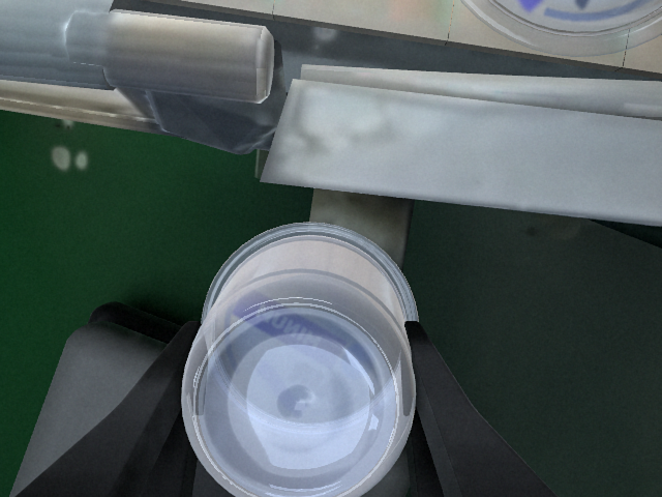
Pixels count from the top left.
**Let me know the depth of the point at (401, 485). (in cm) Round it.**
72

**What distance is the point at (26, 80) from the camera at? (in cm) Round it.**
8

**What's the z-distance of the point at (624, 154) from the camera? (in cm) Round it.**
10

**depth from camera for the point at (96, 347)
(in cm) Round it.**
71

**Under 200 cm from the camera, the point at (116, 332)?**
yes

**the camera and the point at (404, 448) more than 40 cm apart?**
yes

**Give the depth of the point at (97, 488) relative to the camera. (in cm) Round it.**
8

